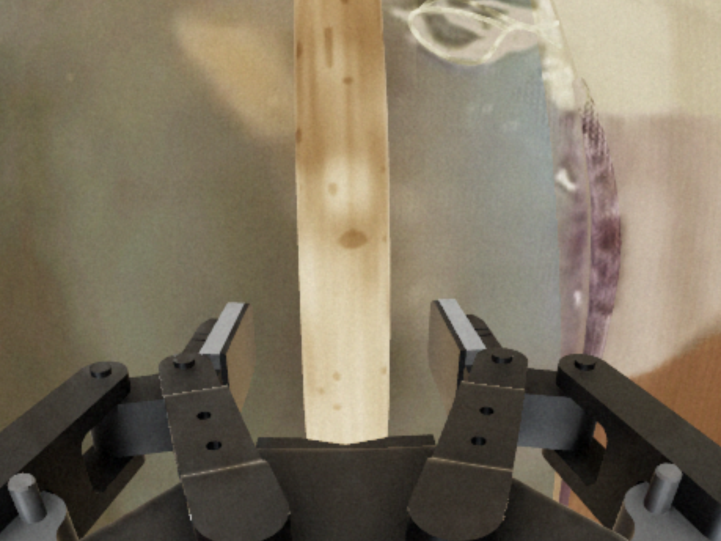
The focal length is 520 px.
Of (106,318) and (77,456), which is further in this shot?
(106,318)

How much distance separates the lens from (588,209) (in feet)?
0.555

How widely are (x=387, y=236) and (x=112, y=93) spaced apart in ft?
0.348

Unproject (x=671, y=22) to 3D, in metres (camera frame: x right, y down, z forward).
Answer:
(0.119, -0.090, 0.157)

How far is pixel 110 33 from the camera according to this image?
0.509 ft

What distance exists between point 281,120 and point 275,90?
0.034 ft

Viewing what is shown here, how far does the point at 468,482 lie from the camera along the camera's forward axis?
64 mm

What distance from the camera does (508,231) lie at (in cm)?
17.1

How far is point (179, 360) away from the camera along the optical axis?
108 millimetres

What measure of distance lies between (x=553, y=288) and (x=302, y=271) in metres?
0.088

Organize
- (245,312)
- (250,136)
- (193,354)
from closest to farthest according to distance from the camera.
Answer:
(193,354) → (245,312) → (250,136)

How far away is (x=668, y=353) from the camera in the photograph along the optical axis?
0.177 metres

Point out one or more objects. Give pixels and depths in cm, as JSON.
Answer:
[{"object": "hammer", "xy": [338, 332], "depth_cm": 15.0}]

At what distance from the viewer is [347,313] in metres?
0.149

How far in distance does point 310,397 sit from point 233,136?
8.7 cm

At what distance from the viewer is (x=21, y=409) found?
0.580ft

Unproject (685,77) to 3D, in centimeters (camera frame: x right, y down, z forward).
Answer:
(12.3, -6.9, 16.1)

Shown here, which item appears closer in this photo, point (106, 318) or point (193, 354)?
point (193, 354)
